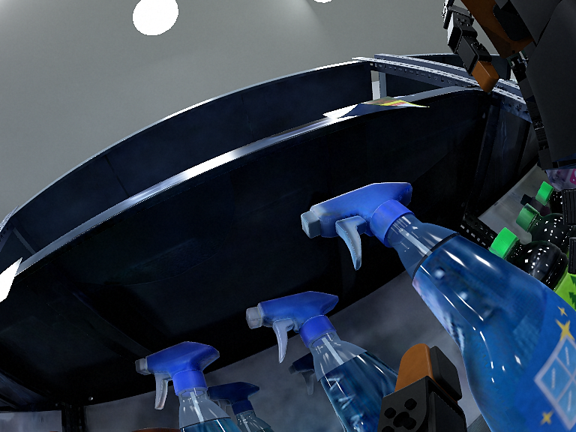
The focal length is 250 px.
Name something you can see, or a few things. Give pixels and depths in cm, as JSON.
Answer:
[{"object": "price tag", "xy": [380, 102], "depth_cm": 26.9}]

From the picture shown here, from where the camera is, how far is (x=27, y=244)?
46.1 centimetres

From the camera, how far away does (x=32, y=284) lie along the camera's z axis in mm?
192

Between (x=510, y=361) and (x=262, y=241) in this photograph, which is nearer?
(x=510, y=361)

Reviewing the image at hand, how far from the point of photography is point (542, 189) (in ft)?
0.73

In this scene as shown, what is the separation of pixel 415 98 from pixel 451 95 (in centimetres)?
8.0

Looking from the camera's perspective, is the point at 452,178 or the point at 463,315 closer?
the point at 463,315

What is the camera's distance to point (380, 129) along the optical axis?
1.005 ft

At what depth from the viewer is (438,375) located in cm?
6.9

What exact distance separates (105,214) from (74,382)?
50.6 cm

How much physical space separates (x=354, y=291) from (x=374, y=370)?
34.2 cm

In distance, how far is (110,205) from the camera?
0.57 meters

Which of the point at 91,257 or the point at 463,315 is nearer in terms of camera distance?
the point at 463,315

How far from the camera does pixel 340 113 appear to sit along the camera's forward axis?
25.7cm

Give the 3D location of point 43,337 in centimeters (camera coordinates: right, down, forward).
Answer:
(-42.1, 20.9, 24.8)

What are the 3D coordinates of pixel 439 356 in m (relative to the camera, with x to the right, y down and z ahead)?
(0.063, 0.058, 0.080)

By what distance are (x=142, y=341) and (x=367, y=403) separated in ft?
1.21

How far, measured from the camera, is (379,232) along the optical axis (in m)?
0.16
